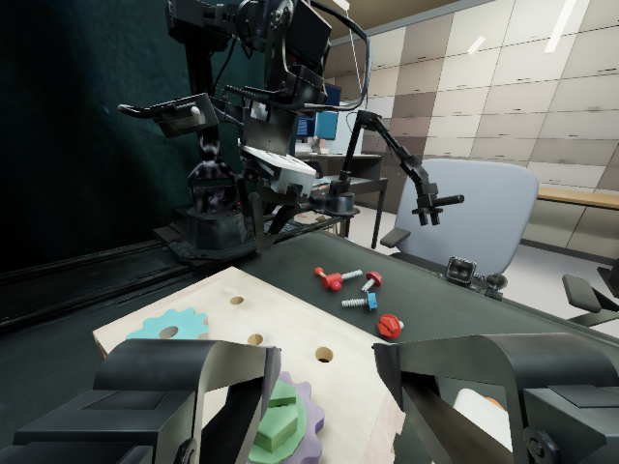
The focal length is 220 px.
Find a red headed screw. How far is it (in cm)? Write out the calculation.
Position in the image: (391, 324)
Opposite edges: (379, 321), (400, 331)
Apparent size = √((400 − 379)² + (331 − 321)²) = 23 px
True size ≈ 3.4 cm
Depth = focal length × true size / apparent size = 220 × 3.4 / 23 = 32.5 cm
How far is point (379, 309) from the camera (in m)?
0.40
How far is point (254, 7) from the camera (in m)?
0.24
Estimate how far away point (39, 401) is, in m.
0.24
